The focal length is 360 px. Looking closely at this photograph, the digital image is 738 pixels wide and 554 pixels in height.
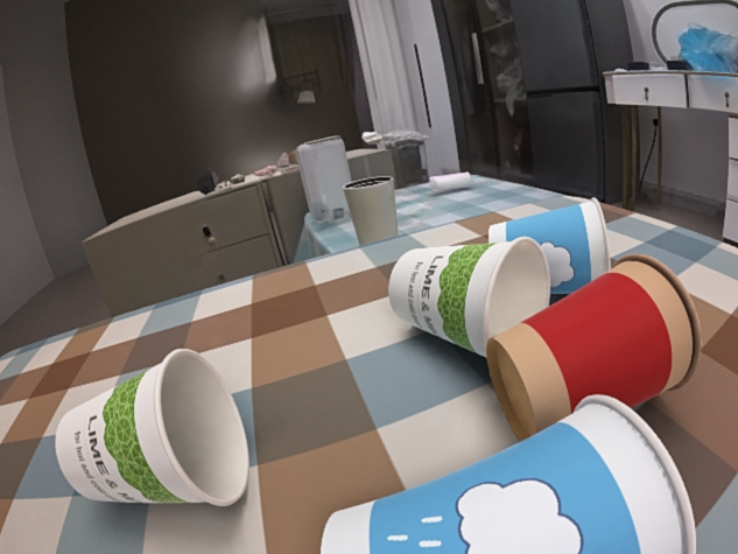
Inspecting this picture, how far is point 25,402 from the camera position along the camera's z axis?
0.212m

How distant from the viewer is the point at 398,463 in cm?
14.4

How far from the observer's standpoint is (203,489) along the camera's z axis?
136 mm

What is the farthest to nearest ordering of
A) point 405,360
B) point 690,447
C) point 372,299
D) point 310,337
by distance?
point 372,299 → point 310,337 → point 405,360 → point 690,447

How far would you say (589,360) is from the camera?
0.110 meters

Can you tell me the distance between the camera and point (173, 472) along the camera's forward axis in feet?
0.333

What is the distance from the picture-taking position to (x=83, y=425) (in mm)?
111

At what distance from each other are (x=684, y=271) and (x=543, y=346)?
23.5cm

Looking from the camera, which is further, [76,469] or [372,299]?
[372,299]

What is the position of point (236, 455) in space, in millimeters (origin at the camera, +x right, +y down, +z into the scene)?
(-67, 90, 156)

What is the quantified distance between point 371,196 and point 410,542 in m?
0.486

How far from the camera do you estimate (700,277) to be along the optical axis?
208 mm

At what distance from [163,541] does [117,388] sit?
74 millimetres

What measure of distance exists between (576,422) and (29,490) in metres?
0.297

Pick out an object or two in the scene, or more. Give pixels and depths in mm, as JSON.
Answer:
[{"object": "white rounded box", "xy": [330, 198], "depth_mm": 861}, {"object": "red paper cup", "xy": [588, 343], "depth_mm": 112}, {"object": "white green paper cup", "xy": [135, 449], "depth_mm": 102}, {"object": "beige tumbler", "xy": [363, 194], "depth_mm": 515}]

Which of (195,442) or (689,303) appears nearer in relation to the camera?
(689,303)

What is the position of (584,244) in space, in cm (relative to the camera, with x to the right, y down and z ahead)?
(13.7, -2.1, 19.7)

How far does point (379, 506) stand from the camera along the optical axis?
0.261 feet
